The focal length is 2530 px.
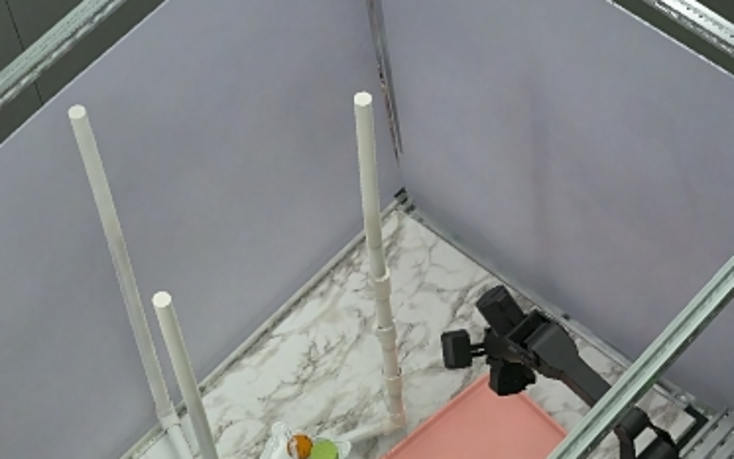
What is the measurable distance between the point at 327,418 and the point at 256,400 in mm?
135

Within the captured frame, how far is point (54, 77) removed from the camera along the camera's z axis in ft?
18.916

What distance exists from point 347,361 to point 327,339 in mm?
60

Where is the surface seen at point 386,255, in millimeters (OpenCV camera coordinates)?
(36, 47, 4673)

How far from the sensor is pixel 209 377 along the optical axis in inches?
180.15

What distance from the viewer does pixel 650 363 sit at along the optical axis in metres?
3.274

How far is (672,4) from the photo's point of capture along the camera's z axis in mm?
3609

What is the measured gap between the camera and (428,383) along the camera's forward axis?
14.799 feet

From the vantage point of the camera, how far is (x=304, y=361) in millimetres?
4563

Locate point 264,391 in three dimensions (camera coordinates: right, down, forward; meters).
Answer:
(-0.183, 0.289, 4.537)

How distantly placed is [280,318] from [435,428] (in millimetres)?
386

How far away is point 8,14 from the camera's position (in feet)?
18.084

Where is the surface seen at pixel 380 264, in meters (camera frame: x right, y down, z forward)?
(0.022, 0.057, 4.043)

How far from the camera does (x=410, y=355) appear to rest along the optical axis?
4.547 meters

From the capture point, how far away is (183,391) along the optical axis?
12.288ft

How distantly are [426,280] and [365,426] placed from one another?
33.6 cm
